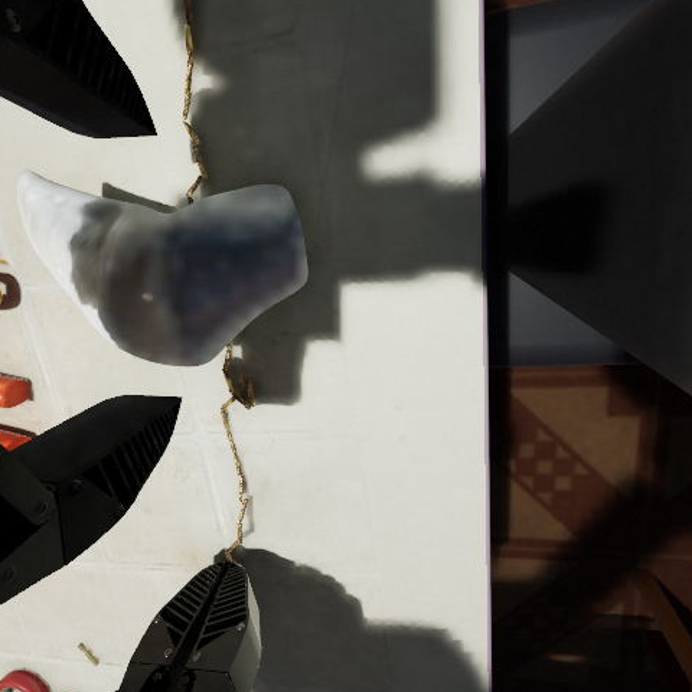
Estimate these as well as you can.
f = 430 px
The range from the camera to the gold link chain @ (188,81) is 7 in.
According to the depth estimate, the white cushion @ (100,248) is 6 in from the camera.
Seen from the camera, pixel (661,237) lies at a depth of 7 in.
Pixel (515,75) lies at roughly 21 in from the camera.
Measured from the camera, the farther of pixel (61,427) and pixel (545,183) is pixel (545,183).
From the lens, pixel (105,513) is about 5 in away.
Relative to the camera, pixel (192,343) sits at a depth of 6 in.
